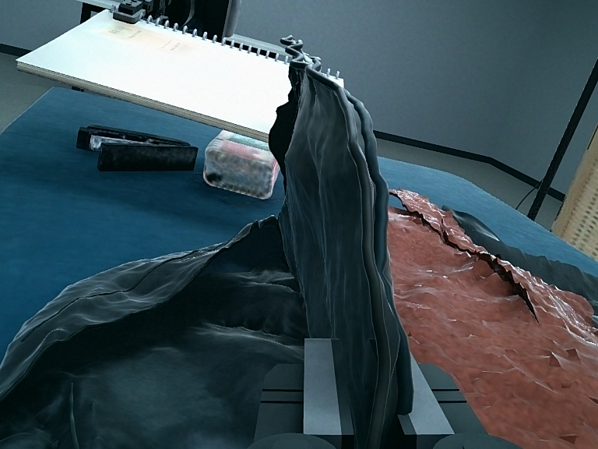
Which has the larger depth value, the black stapler at x=137, y=152 or the white spiral notebook at x=135, y=62? Tell me briefly. Answer: The black stapler lies farther out.
Guess how far the spot at x=214, y=100 is from the lens. Round it. Tell me briefly. Answer: Close to 44 cm.
depth of the light stand at x=546, y=180
Round it. Tell me briefly. Answer: The depth is 127 cm.
So how far away from us is the spot at x=403, y=312 in this picture? Round it. Tell me briefly. Answer: Around 23 cm.
Depth of the spot at x=216, y=411 from the viewer? Round it. Tell me briefly. Answer: The camera is 23 cm from the spot at x=216, y=411.
